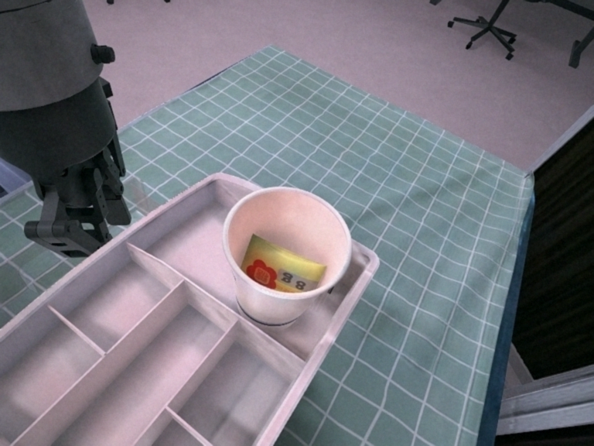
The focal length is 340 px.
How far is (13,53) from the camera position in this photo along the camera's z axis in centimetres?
16.4

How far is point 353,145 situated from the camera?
693mm

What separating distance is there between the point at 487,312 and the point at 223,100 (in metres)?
0.612

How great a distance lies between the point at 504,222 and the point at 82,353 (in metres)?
0.671

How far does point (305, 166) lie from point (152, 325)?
0.459 m

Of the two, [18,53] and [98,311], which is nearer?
[18,53]

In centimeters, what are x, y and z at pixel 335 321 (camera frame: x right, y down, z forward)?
(2.3, 6.0, 20.8)

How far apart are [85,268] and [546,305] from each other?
3.633 ft

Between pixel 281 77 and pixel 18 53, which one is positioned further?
pixel 281 77

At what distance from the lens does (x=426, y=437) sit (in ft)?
1.322

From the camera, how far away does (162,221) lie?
10.52 inches

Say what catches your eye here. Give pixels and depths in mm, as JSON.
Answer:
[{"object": "white paper cup", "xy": [276, 219], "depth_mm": 235}]

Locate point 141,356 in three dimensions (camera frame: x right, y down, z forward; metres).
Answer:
(-0.102, 0.088, 0.226)

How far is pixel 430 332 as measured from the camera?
0.479 metres

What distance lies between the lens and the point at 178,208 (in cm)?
27.4

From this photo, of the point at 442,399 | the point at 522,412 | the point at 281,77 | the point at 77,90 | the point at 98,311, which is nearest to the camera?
the point at 77,90

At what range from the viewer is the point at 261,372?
9.20 inches

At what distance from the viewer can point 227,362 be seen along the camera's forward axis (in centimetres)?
23.3
